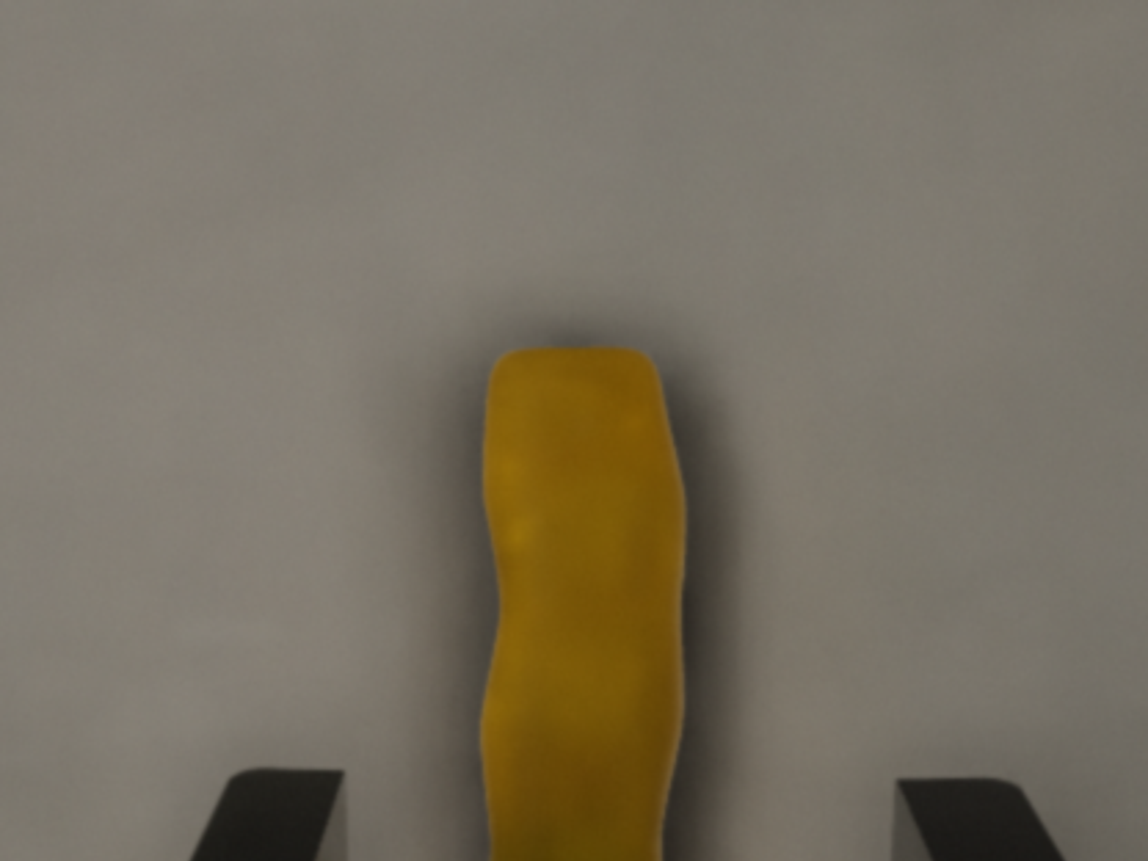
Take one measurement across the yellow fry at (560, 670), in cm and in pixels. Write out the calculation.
Real size ≈ 1.3 cm
Endpoints: (491, 670), (681, 670)
Size in the image = 681 - 491 = 190 px
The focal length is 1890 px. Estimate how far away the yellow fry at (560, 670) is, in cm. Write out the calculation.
Distance from the camera = focal length · real size / size in the image = 1890 · 1.3 / 190 = 12.9 cm
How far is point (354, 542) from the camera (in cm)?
14.4
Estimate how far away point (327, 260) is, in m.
0.146
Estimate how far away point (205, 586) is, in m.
0.143
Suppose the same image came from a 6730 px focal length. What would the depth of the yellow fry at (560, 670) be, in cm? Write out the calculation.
Distance from the camera = focal length · real size / size in the image = 6730 · 1.3 / 190 = 46.0 cm
